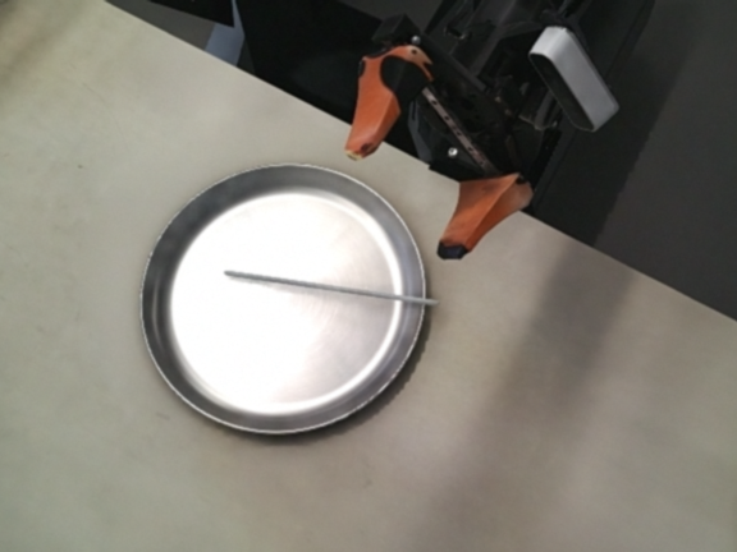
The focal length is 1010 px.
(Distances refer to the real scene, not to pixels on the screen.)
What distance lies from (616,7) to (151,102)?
878 millimetres

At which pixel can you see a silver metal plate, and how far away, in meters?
(270,357), 0.909 meters

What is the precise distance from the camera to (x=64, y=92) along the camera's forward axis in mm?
1017

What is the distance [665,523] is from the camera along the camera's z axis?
0.845 m

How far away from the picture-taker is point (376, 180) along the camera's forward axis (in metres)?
0.968

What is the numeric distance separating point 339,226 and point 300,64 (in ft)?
1.514

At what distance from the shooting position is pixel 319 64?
1.314m

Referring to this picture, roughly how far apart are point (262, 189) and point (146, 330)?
0.570 ft

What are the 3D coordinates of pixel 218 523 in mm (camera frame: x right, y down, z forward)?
(-128, 211, 862)

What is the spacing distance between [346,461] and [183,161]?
0.335m

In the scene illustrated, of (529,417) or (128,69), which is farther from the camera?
(128,69)

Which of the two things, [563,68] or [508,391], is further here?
[508,391]

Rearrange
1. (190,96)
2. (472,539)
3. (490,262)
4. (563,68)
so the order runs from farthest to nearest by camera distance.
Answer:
(190,96) → (490,262) → (472,539) → (563,68)

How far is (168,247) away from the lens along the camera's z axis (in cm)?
94.3

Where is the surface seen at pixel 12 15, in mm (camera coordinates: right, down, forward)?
(-369, -270, 1052)

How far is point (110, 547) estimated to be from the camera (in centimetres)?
85.9

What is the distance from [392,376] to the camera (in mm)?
882

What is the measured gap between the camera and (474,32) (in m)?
0.685
